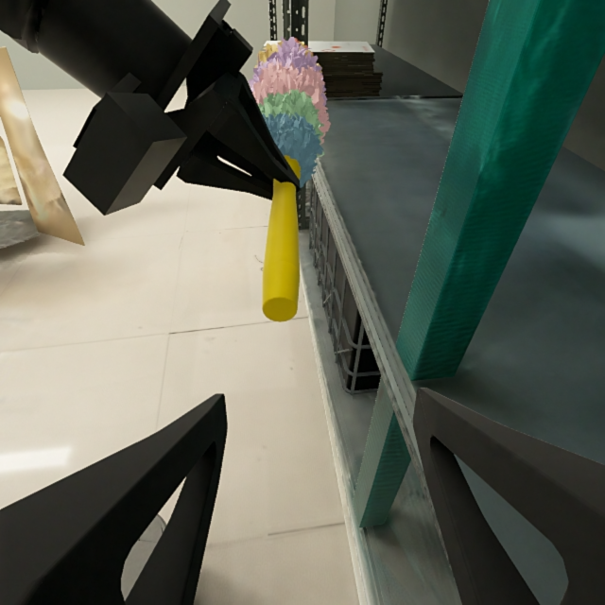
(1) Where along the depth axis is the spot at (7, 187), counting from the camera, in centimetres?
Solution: Roughly 133.8 centimetres.
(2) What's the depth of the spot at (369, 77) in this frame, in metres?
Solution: The spot at (369, 77) sits about 1.156 metres away.
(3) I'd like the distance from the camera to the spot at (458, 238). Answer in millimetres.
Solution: I'd say 255 millimetres.
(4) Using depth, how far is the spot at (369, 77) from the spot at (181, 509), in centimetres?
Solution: roughly 134.1 centimetres
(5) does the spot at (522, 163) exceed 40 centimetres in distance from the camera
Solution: No
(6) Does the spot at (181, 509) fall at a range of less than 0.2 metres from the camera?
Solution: Yes
